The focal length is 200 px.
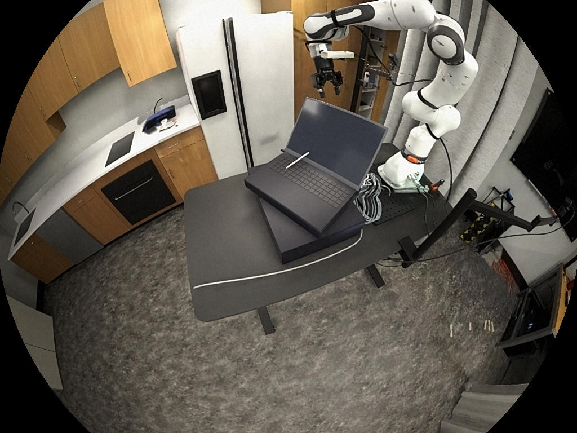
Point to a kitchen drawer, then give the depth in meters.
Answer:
(174, 144), 1.481 meters

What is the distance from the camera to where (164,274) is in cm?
161.8

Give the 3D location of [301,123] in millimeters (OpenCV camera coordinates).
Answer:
(49, -360, 722)

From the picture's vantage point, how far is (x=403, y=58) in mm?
798

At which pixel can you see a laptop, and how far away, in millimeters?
[346,147], 646 millimeters

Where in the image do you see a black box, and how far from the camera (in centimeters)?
(295, 246), 58.5 centimeters

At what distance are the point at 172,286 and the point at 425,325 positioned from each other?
2.251 m

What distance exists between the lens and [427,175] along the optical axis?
1150 mm

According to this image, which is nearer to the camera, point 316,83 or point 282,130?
point 316,83

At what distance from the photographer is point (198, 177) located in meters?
1.881

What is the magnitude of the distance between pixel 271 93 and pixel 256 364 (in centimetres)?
214.0

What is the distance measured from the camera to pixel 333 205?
617mm

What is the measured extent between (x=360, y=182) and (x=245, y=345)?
138.3 centimetres

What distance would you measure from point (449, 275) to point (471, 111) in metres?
1.530

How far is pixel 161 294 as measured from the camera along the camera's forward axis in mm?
1501

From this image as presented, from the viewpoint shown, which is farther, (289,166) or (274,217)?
(289,166)

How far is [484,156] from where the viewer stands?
2.384 ft

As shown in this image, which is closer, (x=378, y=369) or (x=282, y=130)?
(x=378, y=369)

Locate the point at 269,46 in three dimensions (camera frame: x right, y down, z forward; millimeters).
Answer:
(-142, -1278, 1139)

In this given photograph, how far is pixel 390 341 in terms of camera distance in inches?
48.66
